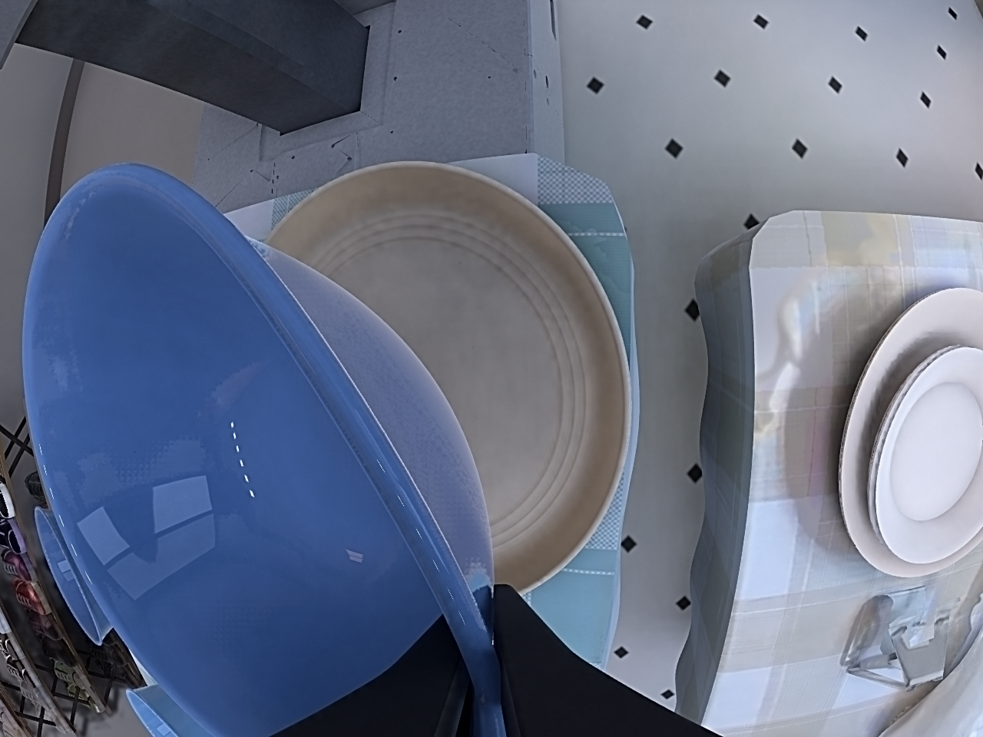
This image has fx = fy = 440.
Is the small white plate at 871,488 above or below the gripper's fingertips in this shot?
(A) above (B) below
A
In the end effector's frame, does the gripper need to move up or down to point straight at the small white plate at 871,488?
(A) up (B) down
B
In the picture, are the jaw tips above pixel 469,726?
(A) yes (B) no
A
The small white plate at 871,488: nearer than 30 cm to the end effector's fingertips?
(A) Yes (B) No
A
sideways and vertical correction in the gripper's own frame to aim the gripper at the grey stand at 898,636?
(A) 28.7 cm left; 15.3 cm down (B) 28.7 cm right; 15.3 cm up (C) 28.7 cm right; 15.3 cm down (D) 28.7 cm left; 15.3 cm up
C
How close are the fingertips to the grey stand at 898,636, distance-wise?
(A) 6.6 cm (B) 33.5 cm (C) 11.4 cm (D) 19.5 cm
B
